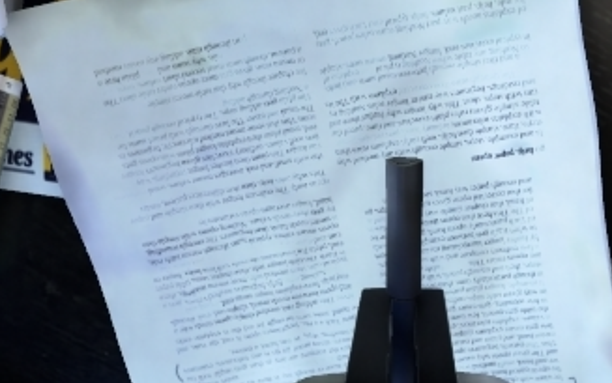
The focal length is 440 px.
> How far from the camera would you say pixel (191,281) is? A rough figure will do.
~22 centimetres
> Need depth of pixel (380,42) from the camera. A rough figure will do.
~17 centimetres
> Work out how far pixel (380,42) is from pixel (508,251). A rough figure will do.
~10 centimetres
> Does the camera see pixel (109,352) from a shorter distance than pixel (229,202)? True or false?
false
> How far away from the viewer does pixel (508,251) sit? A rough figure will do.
~18 centimetres
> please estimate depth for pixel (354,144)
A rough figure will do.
~18 centimetres
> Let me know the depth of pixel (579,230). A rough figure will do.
~17 centimetres
